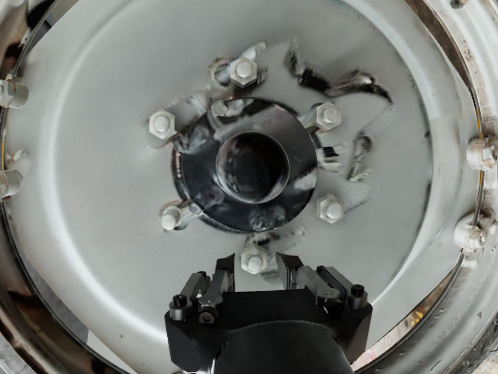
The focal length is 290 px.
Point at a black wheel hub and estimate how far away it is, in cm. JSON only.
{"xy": [249, 180], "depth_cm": 17.1}
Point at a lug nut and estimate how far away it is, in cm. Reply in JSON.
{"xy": [253, 250], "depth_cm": 22.0}
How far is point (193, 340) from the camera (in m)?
0.101
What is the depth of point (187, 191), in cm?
22.4
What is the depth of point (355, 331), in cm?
10.4
